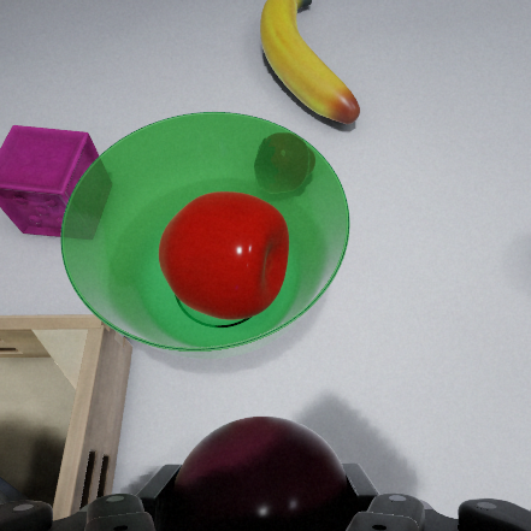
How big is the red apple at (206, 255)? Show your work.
Real size ≈ 7.9 cm
Opposite edges: (159, 255), (288, 255)
Apparent size = 288 - 159 = 129 px
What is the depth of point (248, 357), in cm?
28.6
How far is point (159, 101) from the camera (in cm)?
39.2
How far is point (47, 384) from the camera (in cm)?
27.2
